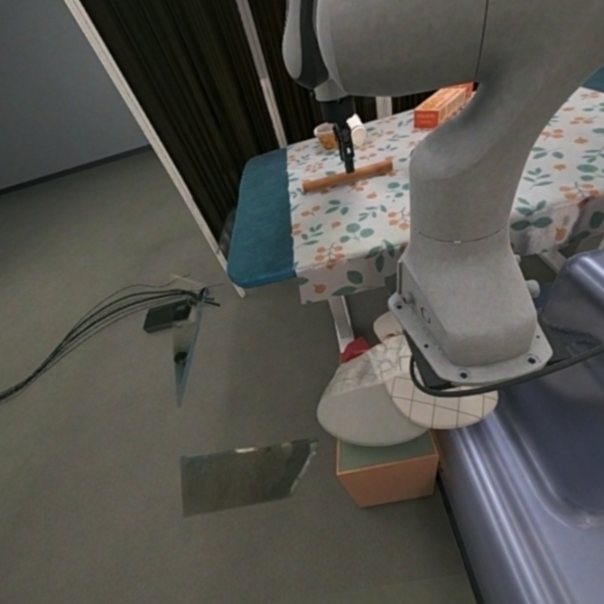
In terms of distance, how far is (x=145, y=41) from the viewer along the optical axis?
3.286 feet

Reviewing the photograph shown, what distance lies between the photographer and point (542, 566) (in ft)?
1.561

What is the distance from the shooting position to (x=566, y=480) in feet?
1.672

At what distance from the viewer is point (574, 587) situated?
45.9 cm

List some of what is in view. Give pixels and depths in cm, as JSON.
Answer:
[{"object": "rolling pin", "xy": [310, 185], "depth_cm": 78.6}, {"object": "dark grey box", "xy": [161, 323], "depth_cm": 169.4}]

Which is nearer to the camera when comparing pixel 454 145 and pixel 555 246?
pixel 454 145

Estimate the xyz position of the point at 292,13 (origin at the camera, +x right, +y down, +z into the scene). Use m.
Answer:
(-0.013, -0.445, 0.452)

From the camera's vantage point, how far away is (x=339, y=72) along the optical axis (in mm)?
248

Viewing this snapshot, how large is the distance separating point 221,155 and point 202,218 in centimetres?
28.3

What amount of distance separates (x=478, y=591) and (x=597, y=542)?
275 mm

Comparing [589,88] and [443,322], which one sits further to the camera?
[589,88]

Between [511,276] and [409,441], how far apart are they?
465 millimetres

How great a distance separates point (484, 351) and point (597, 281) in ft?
0.683

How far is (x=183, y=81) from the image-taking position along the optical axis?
110.7 cm

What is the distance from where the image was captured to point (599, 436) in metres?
0.405

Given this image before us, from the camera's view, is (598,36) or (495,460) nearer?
(598,36)

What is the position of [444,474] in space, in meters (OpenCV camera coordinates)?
(0.335, 0.401, 0.695)

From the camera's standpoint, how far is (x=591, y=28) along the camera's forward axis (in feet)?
0.582
